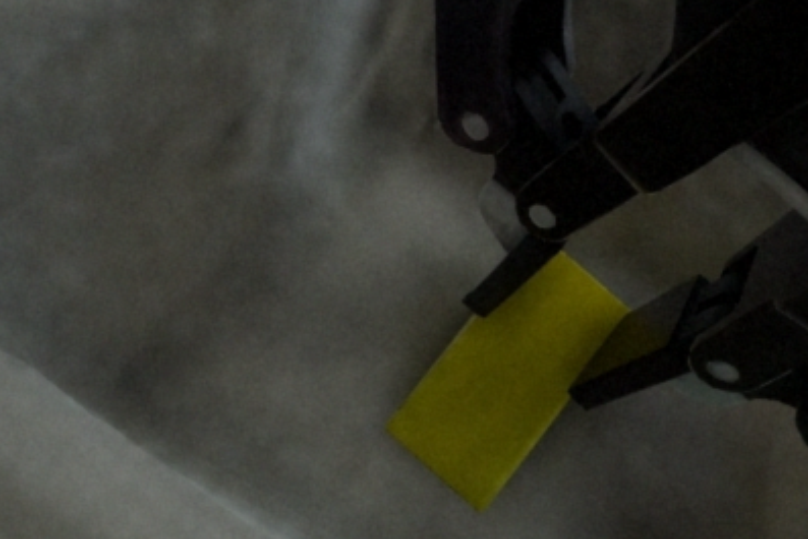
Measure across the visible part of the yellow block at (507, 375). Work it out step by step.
Physical span ≈ 5.9 cm
Opposite edges: (432, 471), (588, 273)
Apparent span = √((588 - 432)² + (471 - 273)²) = 252 px
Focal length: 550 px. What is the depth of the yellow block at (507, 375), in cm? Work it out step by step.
Depth = focal length · physical span / apparent span = 550 · 5.9 / 252 = 12.9 cm
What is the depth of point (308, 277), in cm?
13.5
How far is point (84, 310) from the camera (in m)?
0.086
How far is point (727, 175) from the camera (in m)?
0.145
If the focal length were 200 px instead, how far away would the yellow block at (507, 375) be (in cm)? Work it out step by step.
Depth = focal length · physical span / apparent span = 200 · 5.9 / 252 = 4.7 cm
